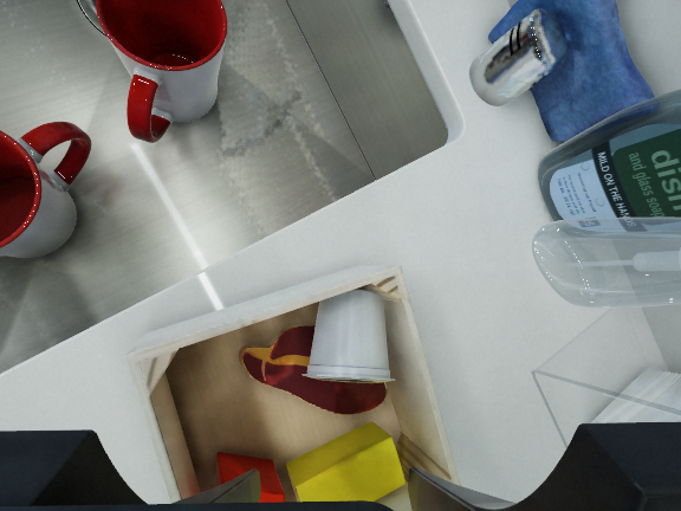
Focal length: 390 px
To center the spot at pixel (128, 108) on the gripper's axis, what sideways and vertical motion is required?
Left: 15.4 centimetres, up: 13.2 centimetres

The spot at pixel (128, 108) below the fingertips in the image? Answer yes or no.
No

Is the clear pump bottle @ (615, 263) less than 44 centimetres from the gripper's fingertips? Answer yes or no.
Yes

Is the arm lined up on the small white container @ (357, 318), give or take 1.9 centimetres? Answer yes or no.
No

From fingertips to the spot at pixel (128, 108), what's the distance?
29.1 centimetres

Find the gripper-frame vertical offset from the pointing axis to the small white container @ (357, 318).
Up: 3.1 centimetres

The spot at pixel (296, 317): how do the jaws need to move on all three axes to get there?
Left: 2.2 centimetres, up: 1.2 centimetres, forward: 10.1 centimetres

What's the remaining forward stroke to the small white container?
6.7 centimetres

